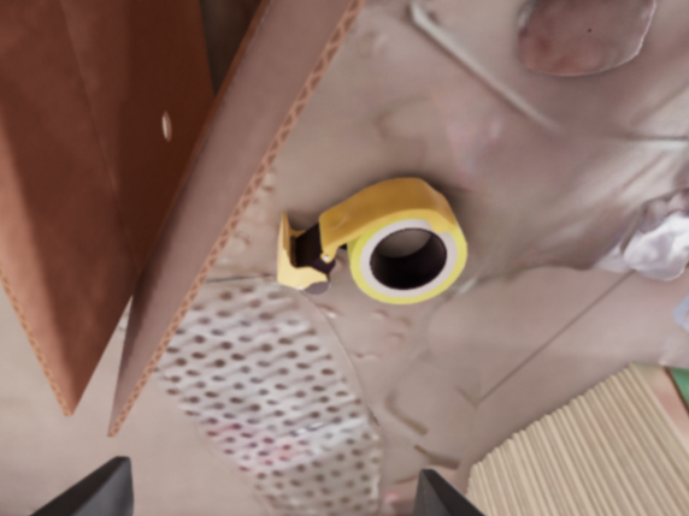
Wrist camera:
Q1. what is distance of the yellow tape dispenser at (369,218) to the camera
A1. The distance from the camera to the yellow tape dispenser at (369,218) is 46.6 centimetres.

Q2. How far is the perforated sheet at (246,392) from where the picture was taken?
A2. Seen from the camera, the perforated sheet at (246,392) lies at a depth of 66.2 centimetres.

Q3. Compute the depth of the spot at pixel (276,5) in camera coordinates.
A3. From where the picture was taken, the spot at pixel (276,5) is about 17.2 centimetres away.

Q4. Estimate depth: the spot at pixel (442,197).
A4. The range from the camera to the spot at pixel (442,197) is 50.6 centimetres.

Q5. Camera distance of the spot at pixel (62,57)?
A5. The z-distance from the camera to the spot at pixel (62,57) is 17.8 centimetres.

